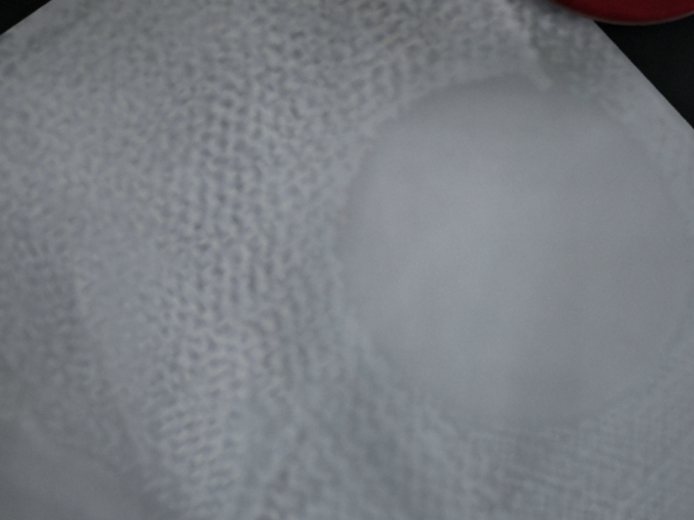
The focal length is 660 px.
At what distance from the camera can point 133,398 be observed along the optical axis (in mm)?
168

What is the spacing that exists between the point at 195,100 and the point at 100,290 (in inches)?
2.29

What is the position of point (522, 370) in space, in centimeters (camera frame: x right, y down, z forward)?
(4.5, 2.9, 17.0)

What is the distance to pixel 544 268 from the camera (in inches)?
6.88

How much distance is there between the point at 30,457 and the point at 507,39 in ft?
0.559

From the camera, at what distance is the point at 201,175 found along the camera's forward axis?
0.588 ft

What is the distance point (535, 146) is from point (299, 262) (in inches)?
2.84

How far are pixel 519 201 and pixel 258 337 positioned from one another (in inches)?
3.11

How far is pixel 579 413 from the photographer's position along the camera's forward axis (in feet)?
0.551

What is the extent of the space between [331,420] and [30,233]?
9.5cm

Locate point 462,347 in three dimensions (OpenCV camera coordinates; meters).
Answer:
(0.030, 0.023, 0.171)

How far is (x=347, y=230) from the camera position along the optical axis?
0.177m

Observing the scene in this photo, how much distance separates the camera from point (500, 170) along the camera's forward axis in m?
0.180

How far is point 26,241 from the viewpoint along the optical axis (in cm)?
17.6

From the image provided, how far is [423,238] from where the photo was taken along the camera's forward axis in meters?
0.176

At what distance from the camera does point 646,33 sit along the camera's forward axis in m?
0.190

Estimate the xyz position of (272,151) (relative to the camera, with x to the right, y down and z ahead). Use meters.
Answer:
(-0.021, -0.030, 0.181)

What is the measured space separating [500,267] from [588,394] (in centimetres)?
3.9
